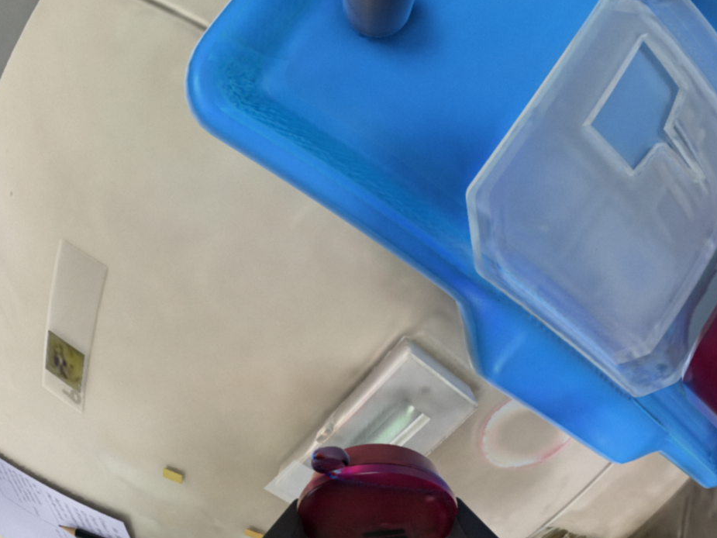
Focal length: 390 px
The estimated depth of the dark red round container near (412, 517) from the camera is eight centimetres.
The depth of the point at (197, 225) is twelve centimetres.
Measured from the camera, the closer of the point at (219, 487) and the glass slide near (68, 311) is the glass slide near (68, 311).
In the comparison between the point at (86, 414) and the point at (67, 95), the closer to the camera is the point at (67, 95).
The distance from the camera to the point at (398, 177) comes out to eleven centimetres.
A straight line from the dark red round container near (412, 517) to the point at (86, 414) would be fifteen centimetres long.
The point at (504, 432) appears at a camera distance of fourteen centimetres.
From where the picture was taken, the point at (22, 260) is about twelve centimetres away.
